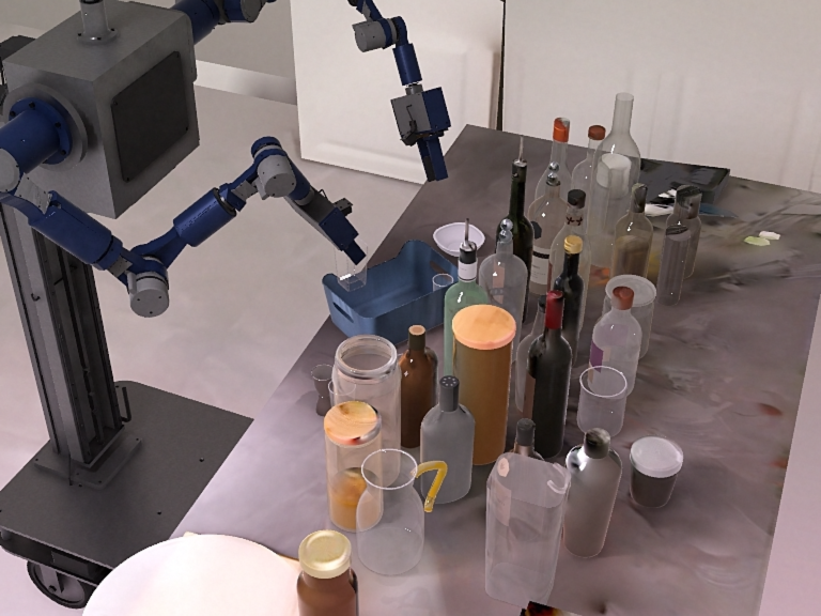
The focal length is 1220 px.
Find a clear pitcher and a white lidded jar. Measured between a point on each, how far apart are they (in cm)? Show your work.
Clear pitcher: pixel (385, 537), depth ≈ 181.8 cm
White lidded jar: pixel (646, 473), depth ≈ 192.8 cm
Offset across the image ≈ 41.7 cm
Depth offset = 192.8 - 181.8 = 11.0 cm
Straight-line distance = sqrt(offset across the image^2 + depth offset^2) = sqrt(41.7^2 + 11.0^2) = 43.1 cm
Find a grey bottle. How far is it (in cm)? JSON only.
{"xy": [579, 524], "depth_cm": 185.0}
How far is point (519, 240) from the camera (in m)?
2.225
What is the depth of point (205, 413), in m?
2.931
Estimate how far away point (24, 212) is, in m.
1.880
